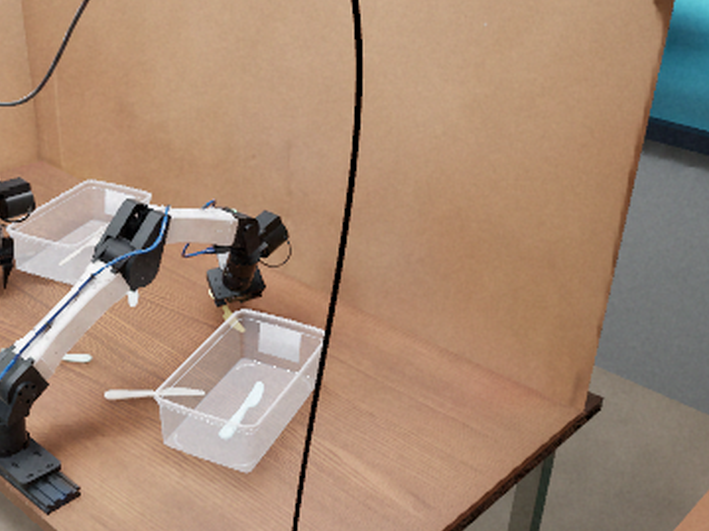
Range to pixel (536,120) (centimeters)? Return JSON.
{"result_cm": 156}
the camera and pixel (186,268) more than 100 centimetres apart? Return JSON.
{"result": true}
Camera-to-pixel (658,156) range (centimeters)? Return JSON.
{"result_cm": 288}
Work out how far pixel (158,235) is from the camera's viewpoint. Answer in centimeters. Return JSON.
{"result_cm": 149}
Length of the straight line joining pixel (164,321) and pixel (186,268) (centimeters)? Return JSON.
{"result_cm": 23}
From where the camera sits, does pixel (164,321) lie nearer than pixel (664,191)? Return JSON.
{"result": true}
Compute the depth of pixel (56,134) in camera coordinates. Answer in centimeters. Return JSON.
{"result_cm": 244}
